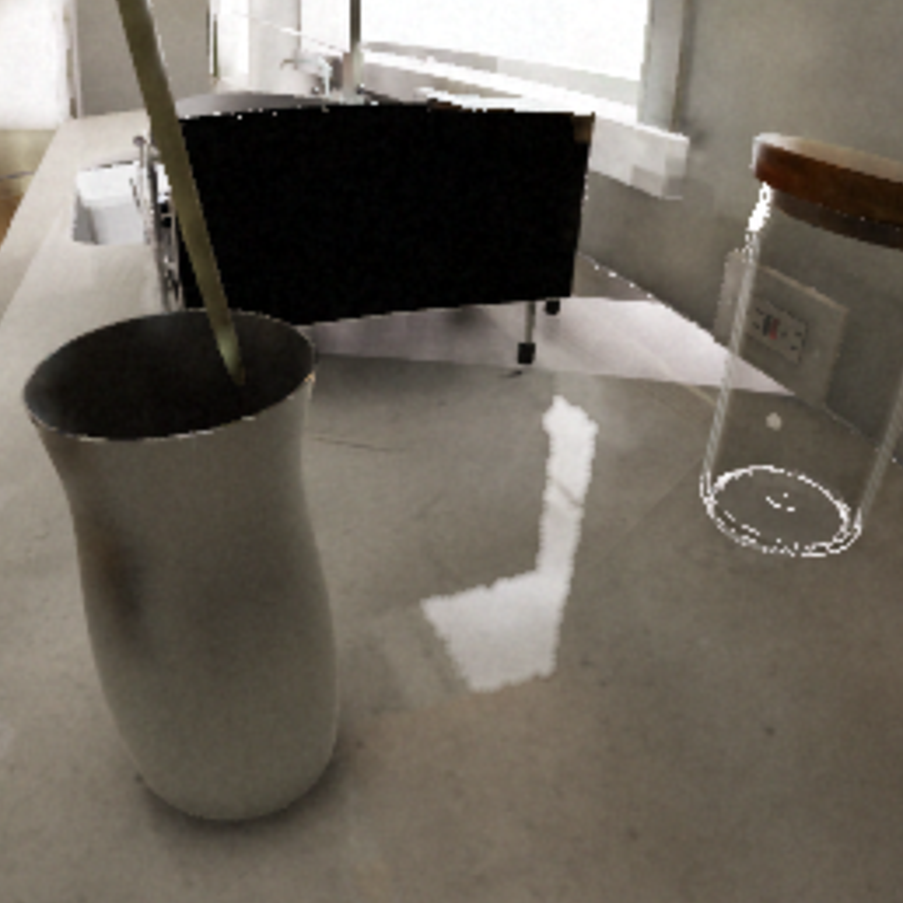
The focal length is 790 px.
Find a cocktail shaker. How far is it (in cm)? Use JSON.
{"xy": [246, 736], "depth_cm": 23.0}
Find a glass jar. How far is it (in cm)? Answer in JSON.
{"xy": [782, 404], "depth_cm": 35.9}
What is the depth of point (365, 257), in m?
0.469
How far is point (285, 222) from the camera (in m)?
0.439
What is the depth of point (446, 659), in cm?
33.4
